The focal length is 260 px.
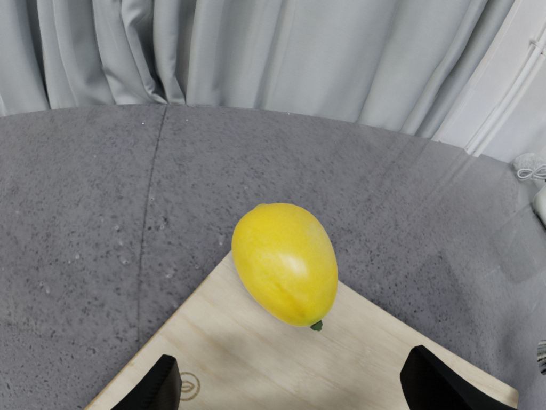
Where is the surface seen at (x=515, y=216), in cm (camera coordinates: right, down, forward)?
(55.9, 2.6, 41.5)

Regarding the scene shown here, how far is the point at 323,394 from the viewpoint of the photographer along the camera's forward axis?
0.472 ft

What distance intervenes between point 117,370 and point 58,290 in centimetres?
8.3

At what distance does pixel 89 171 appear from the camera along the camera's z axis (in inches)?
9.17

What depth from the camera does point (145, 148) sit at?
0.272m

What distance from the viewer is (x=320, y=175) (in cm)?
31.1

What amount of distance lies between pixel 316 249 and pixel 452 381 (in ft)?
0.324

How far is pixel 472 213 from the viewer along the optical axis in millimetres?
359

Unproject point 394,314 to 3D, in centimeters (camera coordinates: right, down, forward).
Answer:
(11.6, 10.4, 21.5)

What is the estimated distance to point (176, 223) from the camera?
0.734 ft

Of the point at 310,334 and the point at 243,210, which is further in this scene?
the point at 243,210

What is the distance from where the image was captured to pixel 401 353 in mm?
171

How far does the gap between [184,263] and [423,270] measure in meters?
0.251

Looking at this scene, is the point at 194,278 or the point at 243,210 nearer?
the point at 194,278

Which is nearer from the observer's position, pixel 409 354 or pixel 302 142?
pixel 409 354

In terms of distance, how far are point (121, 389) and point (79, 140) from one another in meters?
0.283

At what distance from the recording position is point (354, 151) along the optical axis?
36.5cm

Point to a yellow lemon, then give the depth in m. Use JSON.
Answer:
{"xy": [300, 282], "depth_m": 0.136}
